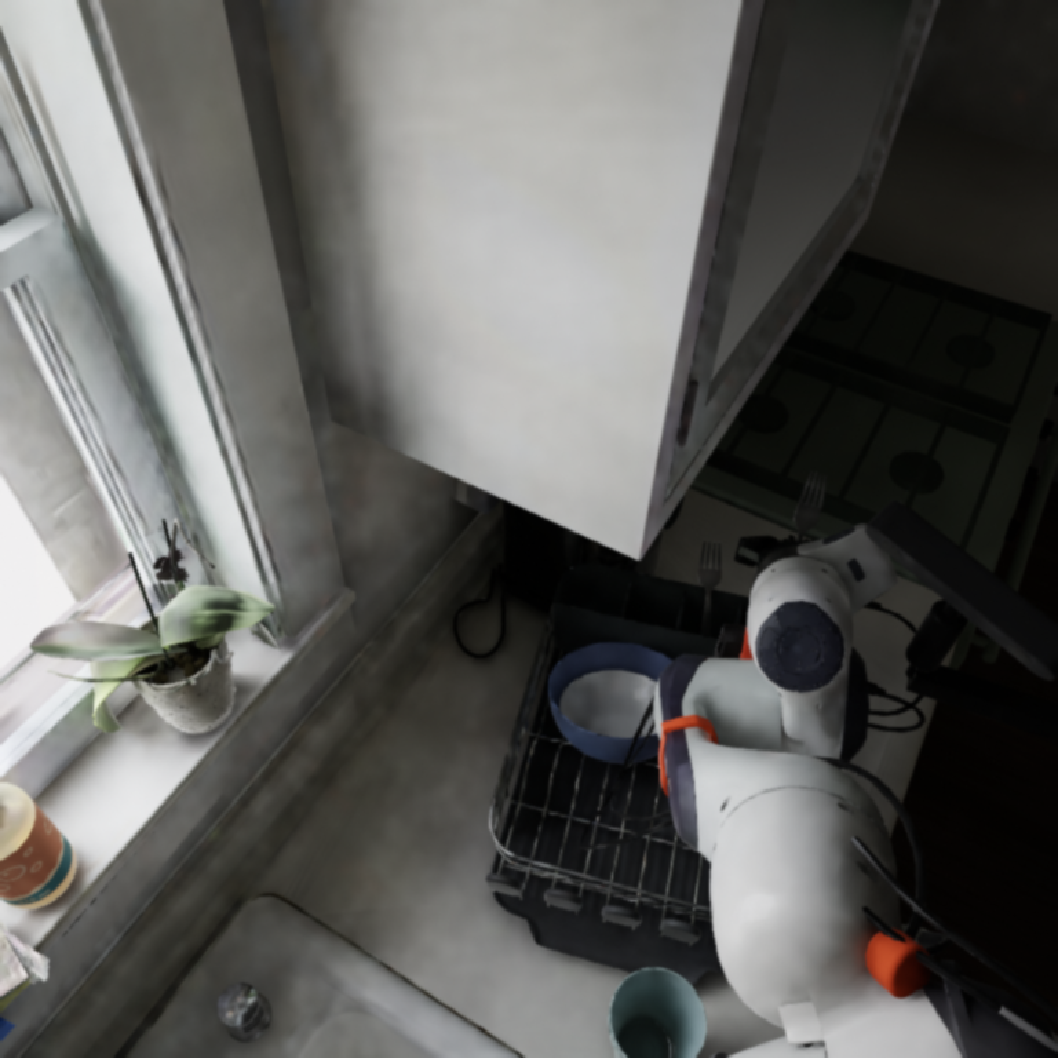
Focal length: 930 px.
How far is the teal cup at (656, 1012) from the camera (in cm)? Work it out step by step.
Physical span: about 8.8 cm
Edge pixels: (610, 1012), (704, 1012)
Apparent span = 704 - 610 = 94 px
Distance = focal length * physical span / apparent span = 930 * 8.8 / 94 = 87.1 cm
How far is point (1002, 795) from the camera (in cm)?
211.8
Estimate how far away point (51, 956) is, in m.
0.80
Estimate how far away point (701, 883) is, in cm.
104.7
